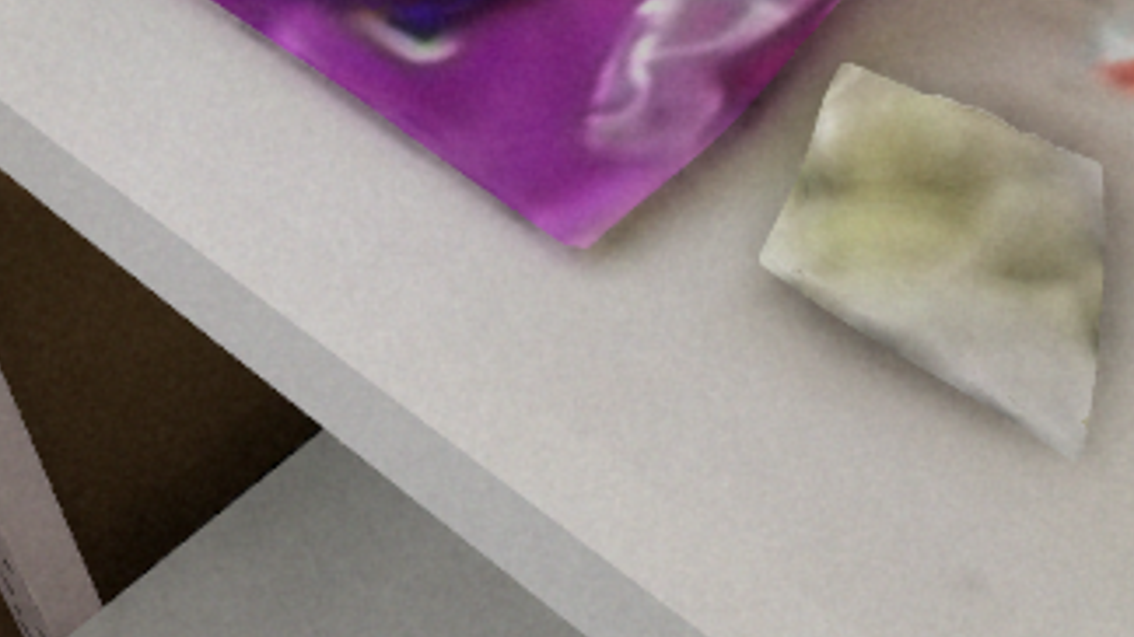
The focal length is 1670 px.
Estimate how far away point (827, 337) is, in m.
0.296
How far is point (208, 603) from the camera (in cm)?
79.2
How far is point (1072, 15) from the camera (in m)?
0.340
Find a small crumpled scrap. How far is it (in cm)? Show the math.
Position in the image: (925, 204)
Endpoints: (798, 182), (1098, 317)
Size in the image = √((1098 − 798)² + (317 − 182)²) = 329 px
True size ≈ 5.7 cm
Distance = focal length × true size / size in the image = 1670 × 5.7 / 329 = 28.9 cm
